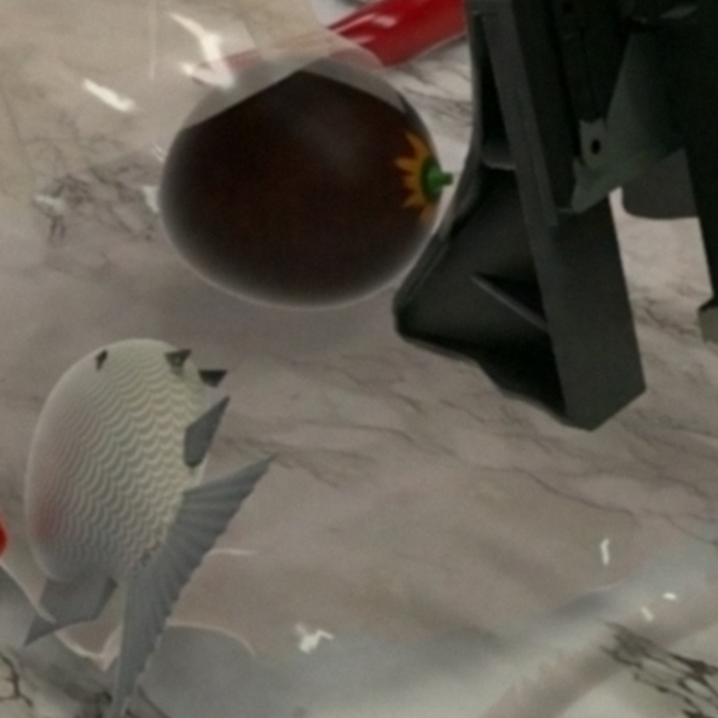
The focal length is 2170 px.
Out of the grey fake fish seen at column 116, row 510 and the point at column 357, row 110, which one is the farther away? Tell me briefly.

Farther: the point at column 357, row 110

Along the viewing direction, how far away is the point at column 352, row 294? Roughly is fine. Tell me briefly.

It's about 64 cm away.

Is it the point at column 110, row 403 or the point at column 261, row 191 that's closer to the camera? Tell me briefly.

The point at column 110, row 403, it seems.

